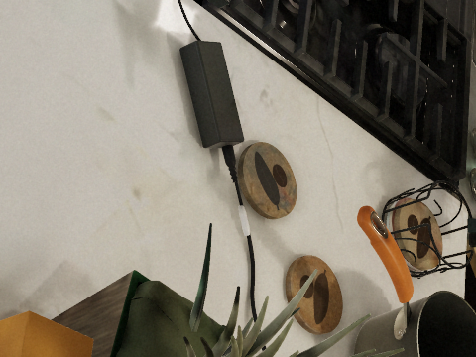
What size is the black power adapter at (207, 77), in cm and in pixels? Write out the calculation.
Physical size ≈ 12.9 cm
Edge pixels: (198, 40), (224, 145)
Apparent size = √((224 - 198)² + (145 - 40)²) = 108 px
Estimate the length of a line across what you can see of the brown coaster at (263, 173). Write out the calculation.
Physical size ≈ 9.7 cm
Edge pixels: (249, 145), (284, 215)
Apparent size = √((284 - 249)² + (215 - 145)²) = 78 px
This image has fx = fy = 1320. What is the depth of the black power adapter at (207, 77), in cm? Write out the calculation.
Distance from the camera = focal length × physical size / apparent size = 1320 × 12.9 / 108 = 157.7 cm
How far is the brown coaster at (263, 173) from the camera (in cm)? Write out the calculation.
Distance from the camera = focal length × physical size / apparent size = 1320 × 9.7 / 78 = 164.2 cm
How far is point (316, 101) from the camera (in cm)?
175.8
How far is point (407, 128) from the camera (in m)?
1.853
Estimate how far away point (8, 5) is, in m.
1.399
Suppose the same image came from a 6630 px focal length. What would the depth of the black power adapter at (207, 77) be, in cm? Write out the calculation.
Distance from the camera = focal length × physical size / apparent size = 6630 × 12.9 / 108 = 791.9 cm
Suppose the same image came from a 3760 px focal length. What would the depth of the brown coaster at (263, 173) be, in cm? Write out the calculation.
Distance from the camera = focal length × physical size / apparent size = 3760 × 9.7 / 78 = 467.6 cm
